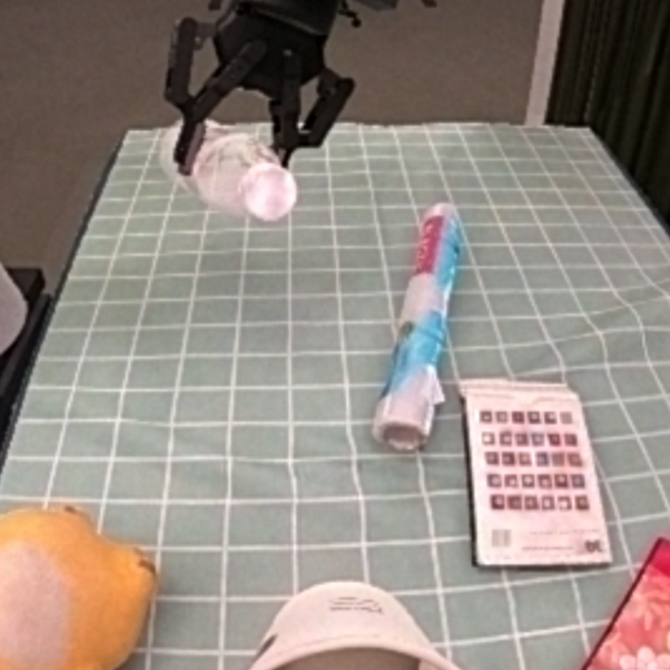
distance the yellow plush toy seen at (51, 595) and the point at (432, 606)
9 inches
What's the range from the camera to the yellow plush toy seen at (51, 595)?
12 inches
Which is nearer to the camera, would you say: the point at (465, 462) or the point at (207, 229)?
the point at (465, 462)
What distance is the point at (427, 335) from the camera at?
21 inches
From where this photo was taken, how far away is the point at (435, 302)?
22 inches
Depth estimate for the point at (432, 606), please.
16 inches
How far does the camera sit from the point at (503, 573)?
17 inches
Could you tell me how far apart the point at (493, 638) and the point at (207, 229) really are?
20 inches
